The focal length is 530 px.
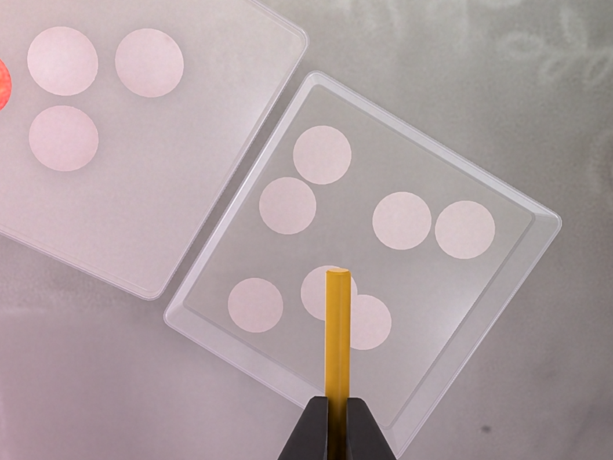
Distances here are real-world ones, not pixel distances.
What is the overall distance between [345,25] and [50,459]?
0.18 metres

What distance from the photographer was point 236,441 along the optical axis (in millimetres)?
180

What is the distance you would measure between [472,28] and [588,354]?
0.354 feet

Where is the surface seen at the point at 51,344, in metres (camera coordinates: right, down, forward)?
(-0.088, 0.039, 0.180)

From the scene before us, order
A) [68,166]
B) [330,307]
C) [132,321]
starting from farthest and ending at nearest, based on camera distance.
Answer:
[132,321] → [68,166] → [330,307]

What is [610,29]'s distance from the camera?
159 millimetres

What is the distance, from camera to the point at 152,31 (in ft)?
0.48

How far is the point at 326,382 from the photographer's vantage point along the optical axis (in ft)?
0.34

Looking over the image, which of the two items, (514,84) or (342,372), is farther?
(514,84)

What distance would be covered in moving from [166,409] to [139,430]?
0.041 ft

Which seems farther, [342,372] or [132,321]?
[132,321]

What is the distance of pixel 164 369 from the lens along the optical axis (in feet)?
0.59

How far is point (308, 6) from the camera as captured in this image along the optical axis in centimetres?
16.3

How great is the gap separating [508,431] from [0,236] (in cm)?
18.1

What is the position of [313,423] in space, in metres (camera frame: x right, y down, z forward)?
(0.001, 0.033, 0.090)

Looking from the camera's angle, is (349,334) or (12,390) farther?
(12,390)

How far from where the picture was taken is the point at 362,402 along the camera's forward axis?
0.10 metres

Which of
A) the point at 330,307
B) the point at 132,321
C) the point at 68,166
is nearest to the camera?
the point at 330,307

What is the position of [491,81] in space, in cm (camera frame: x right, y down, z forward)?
(5.6, -4.5, 16.3)

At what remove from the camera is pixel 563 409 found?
0.567 feet

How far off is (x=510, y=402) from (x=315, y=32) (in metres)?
0.13

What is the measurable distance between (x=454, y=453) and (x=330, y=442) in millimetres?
90

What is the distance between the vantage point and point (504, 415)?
0.17 m
